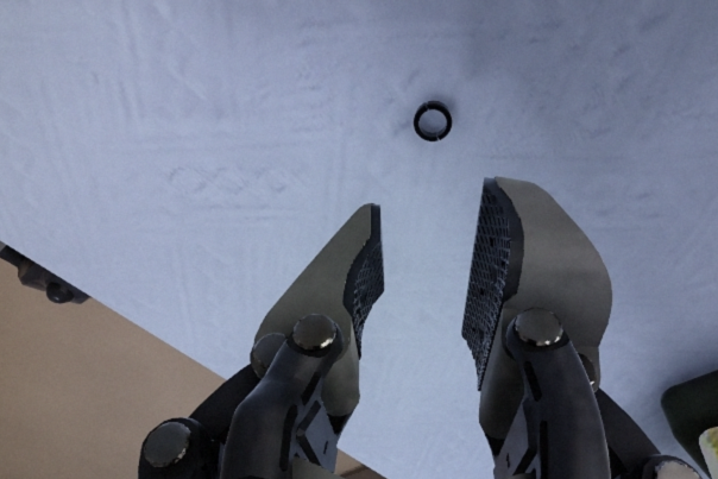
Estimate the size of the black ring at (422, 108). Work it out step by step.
Real size ≈ 1.3 cm
Edges: (432, 101), (432, 141)
Apparent size = 141 - 101 = 40 px
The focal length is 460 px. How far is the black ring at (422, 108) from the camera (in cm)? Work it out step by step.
Distance from the camera = focal length * real size / apparent size = 460 * 1.3 / 40 = 14.9 cm
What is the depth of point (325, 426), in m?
0.088
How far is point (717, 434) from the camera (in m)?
0.200
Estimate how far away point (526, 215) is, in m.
0.088
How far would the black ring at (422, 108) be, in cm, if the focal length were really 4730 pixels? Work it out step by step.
Distance from the camera = focal length * real size / apparent size = 4730 * 1.3 / 40 = 153.7 cm
